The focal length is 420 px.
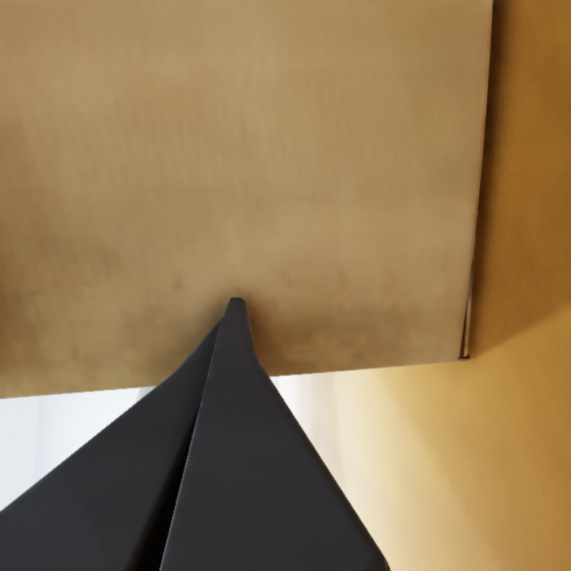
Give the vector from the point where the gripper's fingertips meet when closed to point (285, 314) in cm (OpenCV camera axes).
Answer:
(1.2, -0.2, 0.1)

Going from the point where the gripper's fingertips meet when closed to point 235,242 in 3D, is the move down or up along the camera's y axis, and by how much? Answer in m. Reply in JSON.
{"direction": "up", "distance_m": 0.020}

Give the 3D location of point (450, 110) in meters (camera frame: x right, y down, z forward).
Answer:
(0.039, -0.041, 0.099)

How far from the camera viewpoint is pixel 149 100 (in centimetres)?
9.2

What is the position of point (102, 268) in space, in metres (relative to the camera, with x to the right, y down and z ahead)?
(-0.045, -0.004, 0.102)

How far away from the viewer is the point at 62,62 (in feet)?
0.289

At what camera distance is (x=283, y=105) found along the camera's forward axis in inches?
3.73

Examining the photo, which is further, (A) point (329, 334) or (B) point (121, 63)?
(A) point (329, 334)

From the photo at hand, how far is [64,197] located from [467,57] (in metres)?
0.098

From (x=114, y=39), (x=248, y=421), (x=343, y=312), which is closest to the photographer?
(x=248, y=421)

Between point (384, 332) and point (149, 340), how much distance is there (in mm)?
63

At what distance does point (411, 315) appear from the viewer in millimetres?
114

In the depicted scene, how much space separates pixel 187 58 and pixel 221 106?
1.2 centimetres

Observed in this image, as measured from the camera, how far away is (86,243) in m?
0.099

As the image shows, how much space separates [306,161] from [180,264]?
0.129ft

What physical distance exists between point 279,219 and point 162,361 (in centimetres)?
4.9

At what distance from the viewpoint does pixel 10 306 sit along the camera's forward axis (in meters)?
0.102

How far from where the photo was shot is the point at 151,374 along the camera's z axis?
0.370ft

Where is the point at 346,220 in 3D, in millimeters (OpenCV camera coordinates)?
(15, -16, 104)

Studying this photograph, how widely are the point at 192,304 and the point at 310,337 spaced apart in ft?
0.107

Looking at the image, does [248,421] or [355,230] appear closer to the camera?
[248,421]

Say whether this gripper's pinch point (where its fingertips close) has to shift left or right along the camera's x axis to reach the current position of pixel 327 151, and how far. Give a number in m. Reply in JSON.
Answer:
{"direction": "right", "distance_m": 0.023}

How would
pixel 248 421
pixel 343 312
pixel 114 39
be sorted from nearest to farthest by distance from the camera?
pixel 248 421
pixel 114 39
pixel 343 312

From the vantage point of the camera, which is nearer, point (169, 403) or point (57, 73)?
point (169, 403)

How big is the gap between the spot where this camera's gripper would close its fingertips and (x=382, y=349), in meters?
0.041

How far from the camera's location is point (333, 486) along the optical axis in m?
0.044

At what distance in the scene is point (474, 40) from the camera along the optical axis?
0.095m
